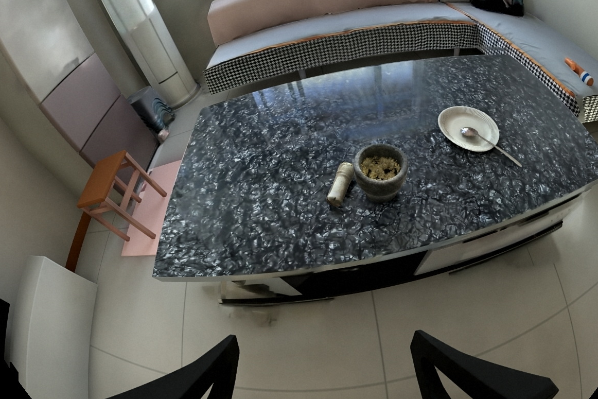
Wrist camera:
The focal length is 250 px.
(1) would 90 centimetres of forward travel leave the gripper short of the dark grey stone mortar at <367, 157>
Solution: no
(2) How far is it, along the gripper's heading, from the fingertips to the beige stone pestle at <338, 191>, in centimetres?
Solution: 41.5 centimetres
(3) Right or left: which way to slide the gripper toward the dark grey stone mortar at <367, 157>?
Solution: right
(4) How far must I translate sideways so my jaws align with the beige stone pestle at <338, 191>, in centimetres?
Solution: right 5.2 centimetres
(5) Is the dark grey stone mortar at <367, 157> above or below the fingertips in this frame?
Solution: above
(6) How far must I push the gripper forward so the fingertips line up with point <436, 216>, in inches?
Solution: 14.0 inches
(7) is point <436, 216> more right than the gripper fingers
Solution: yes
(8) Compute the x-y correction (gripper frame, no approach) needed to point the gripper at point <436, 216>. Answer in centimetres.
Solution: right 25.4 centimetres, then down 5.9 centimetres
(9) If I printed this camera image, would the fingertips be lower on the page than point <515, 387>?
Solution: no
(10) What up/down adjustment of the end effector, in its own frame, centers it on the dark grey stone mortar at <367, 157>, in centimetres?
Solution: up 5.4 centimetres
